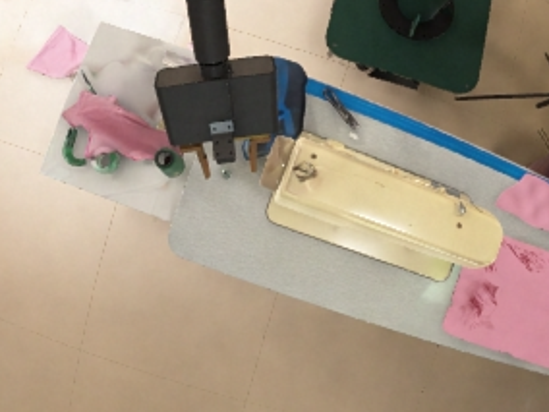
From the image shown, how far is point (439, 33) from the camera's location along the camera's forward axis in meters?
1.44

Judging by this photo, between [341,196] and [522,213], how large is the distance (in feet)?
1.53

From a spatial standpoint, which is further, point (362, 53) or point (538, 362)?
point (362, 53)

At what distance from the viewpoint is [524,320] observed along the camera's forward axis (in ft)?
3.03

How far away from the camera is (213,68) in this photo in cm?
55.4

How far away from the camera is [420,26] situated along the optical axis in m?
1.44

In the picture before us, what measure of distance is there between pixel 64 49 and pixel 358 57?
1.02 m

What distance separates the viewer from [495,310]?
0.92m

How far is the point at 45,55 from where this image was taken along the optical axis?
1625mm

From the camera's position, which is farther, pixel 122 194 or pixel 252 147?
pixel 122 194

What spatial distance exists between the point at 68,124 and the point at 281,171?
0.50m

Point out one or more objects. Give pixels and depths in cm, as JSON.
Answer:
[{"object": "pink fabric offcut", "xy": [540, 194], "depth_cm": 93.5}, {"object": "cream sewing machine", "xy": [364, 190], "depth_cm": 70.7}, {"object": "crumpled pink fabric", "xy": [101, 117], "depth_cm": 92.5}, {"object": "white table", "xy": [122, 51], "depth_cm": 95.5}]

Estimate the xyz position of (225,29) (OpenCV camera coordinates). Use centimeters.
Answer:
(-5.7, -19.3, 52.9)

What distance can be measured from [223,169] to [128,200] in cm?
20.3

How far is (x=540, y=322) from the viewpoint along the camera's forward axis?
926 mm

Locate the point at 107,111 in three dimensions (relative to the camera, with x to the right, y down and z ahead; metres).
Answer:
(-0.325, -0.182, 0.926)

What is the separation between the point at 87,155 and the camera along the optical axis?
3.037ft

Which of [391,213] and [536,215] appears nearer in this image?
[391,213]
